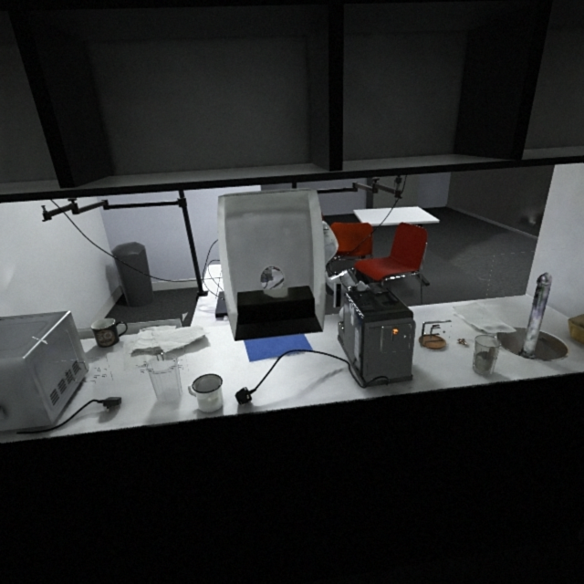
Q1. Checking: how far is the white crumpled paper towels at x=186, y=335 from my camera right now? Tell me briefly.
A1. 1527 mm or so.

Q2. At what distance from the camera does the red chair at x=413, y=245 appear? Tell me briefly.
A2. 3422 mm or so.

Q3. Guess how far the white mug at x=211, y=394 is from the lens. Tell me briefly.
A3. Maybe 1098 mm.

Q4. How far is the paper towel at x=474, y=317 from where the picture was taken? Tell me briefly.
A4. 1579 mm or so.

